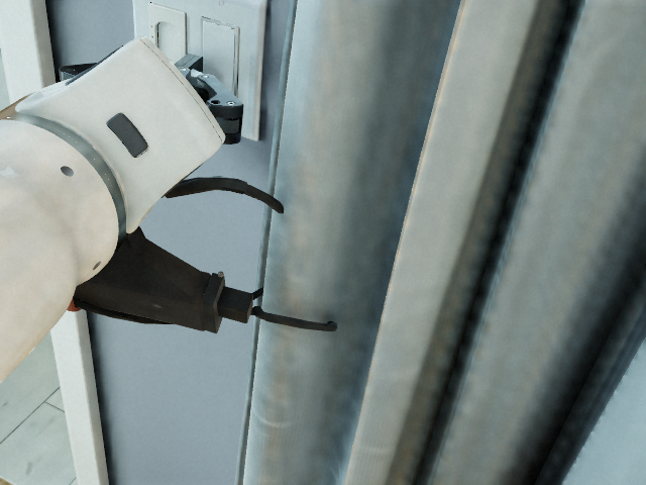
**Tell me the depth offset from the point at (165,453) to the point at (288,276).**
-17.8 inches.

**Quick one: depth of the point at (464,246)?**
14.8 inches.

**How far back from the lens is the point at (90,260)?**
12.0 inches.

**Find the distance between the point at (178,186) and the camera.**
14.4 inches.

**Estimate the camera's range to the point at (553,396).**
18.7 inches.

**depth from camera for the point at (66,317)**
30.5 inches.

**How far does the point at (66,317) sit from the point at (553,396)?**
21.7 inches.

